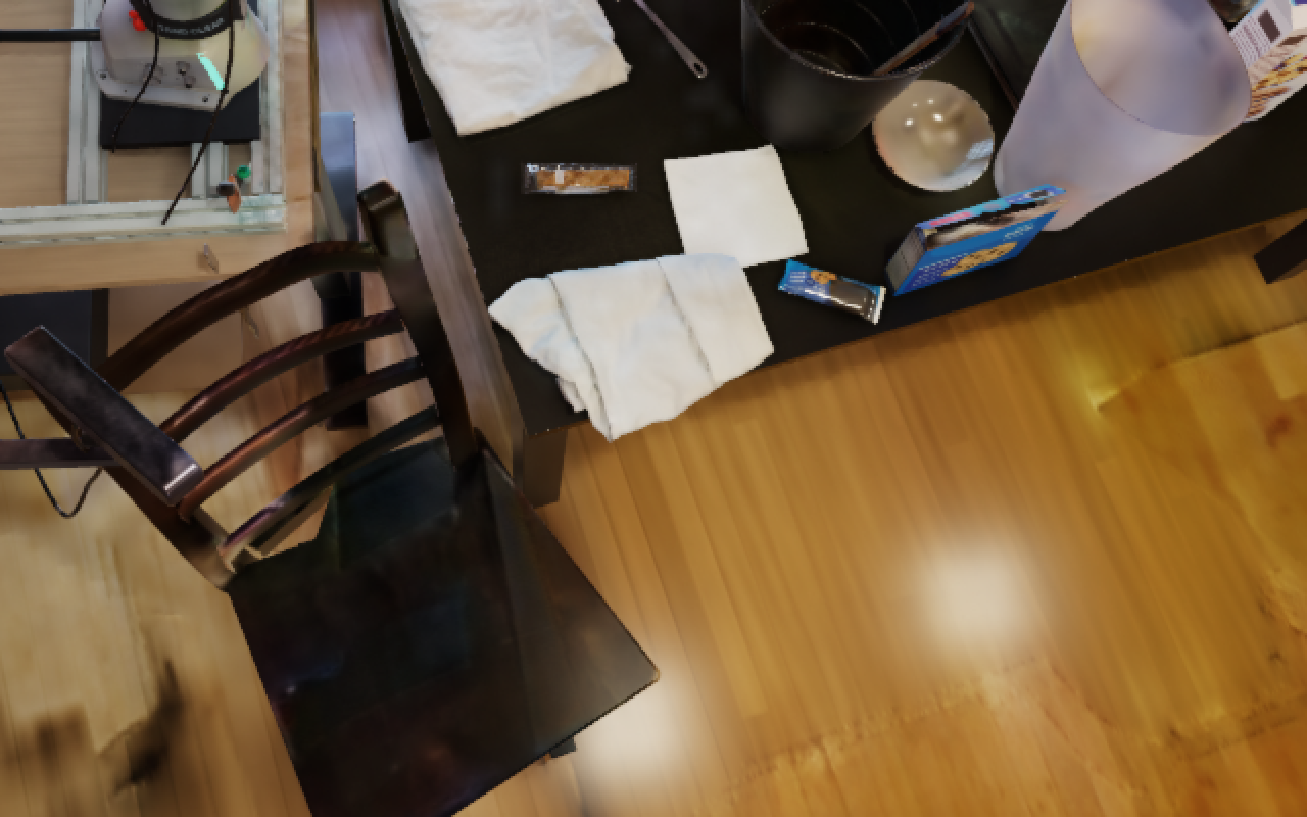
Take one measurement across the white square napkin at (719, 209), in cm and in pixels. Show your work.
Actual size: about 16.1 cm
Opposite edges: (676, 219), (790, 195)
Apparent size = sqrt((790 - 676)^2 + (219 - 195)^2) = 116 px
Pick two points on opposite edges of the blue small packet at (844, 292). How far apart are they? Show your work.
Actual size: about 13.5 cm
Opposite edges: (785, 273), (881, 305)
Apparent size = sqrt((881 - 785)^2 + (305 - 273)^2) = 101 px
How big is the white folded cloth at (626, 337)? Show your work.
Actual size: about 28.1 cm
Opposite edges: (545, 369), (751, 290)
Apparent size = sqrt((751 - 545)^2 + (369 - 290)^2) = 221 px
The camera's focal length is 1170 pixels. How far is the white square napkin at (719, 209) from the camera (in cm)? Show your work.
Distance = focal length * actual size / apparent size = 1170 * 16.1 / 116 = 162.4 cm
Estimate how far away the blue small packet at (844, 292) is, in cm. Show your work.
Distance = focal length * actual size / apparent size = 1170 * 13.5 / 101 = 156.4 cm
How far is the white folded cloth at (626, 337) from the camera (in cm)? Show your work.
Distance = focal length * actual size / apparent size = 1170 * 28.1 / 221 = 148.8 cm
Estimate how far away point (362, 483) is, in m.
1.719
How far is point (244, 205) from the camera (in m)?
1.473
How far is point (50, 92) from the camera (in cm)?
153.1
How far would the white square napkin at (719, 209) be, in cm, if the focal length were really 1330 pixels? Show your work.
Distance = focal length * actual size / apparent size = 1330 * 16.1 / 116 = 184.6 cm
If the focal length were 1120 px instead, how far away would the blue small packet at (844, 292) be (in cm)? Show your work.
Distance = focal length * actual size / apparent size = 1120 * 13.5 / 101 = 149.7 cm
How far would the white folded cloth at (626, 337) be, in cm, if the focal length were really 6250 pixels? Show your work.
Distance = focal length * actual size / apparent size = 6250 * 28.1 / 221 = 794.7 cm
